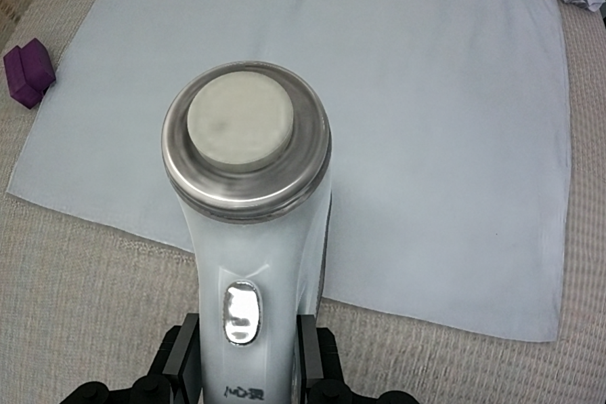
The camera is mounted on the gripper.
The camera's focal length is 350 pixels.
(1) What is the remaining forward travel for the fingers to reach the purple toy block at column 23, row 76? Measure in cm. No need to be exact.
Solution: Roughly 16 centimetres.
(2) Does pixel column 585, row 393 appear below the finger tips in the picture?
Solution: Yes.
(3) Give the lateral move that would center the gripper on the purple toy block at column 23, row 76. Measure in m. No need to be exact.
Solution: Left: 0.21 metres.
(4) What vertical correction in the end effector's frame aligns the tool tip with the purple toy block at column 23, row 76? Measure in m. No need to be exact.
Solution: Up: 0.13 metres.
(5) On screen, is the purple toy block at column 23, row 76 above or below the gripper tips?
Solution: Above.
